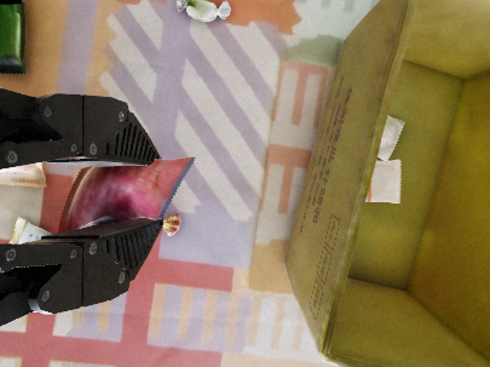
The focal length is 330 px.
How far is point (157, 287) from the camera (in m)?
0.326
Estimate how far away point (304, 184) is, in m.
0.328
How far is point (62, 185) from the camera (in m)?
0.314
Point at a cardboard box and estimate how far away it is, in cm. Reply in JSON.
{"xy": [402, 297], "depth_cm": 32.2}
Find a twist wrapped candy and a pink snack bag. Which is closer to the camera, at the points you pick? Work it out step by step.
Twist wrapped candy: at (211, 10), depth ≈ 30.7 cm
Pink snack bag: at (115, 199), depth ≈ 16.6 cm
Comparison: 16.6 < 30.7
Answer: pink snack bag
